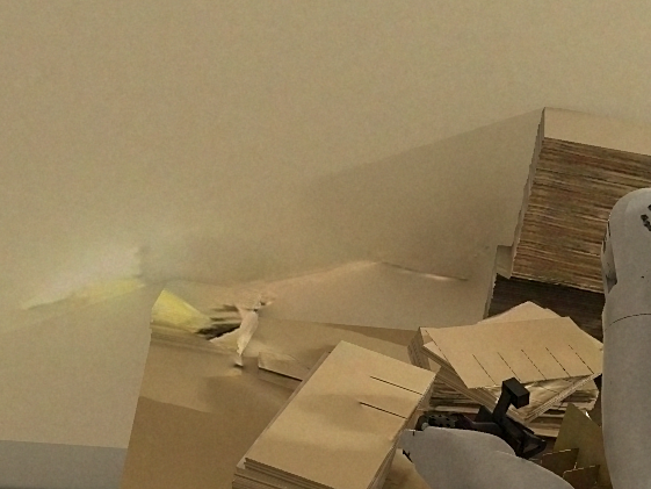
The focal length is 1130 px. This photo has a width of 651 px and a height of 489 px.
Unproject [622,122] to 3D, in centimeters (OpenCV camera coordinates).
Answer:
(61.3, -25.2, 233.4)

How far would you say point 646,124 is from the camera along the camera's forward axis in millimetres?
2340

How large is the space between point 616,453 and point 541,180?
3.492 ft

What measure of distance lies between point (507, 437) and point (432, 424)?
0.14 metres

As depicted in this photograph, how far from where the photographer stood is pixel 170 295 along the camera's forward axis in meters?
2.48

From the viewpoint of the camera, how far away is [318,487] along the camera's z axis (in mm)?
1743

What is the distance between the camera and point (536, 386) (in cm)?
205.8

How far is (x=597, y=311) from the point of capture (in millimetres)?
2398

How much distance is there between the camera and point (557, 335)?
7.204ft

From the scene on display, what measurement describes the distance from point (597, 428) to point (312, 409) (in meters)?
0.48

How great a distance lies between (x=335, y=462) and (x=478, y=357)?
1.409 ft

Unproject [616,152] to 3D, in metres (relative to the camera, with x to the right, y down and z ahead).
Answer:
(0.568, -0.179, 2.201)

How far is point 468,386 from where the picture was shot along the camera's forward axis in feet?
6.57

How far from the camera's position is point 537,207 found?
2.29 meters

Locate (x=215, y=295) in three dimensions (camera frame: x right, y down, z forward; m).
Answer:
(-0.238, 0.113, 2.496)

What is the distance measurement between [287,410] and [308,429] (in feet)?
0.19

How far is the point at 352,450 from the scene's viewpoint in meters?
1.82

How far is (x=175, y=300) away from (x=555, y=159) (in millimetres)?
854
